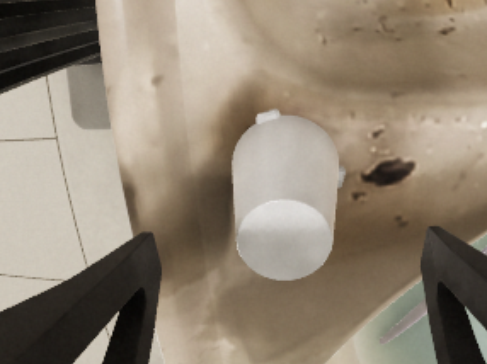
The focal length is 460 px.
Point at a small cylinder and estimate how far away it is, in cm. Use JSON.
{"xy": [283, 155], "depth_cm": 12.8}
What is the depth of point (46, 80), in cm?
108.2
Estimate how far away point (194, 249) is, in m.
0.169
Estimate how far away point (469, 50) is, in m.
0.180
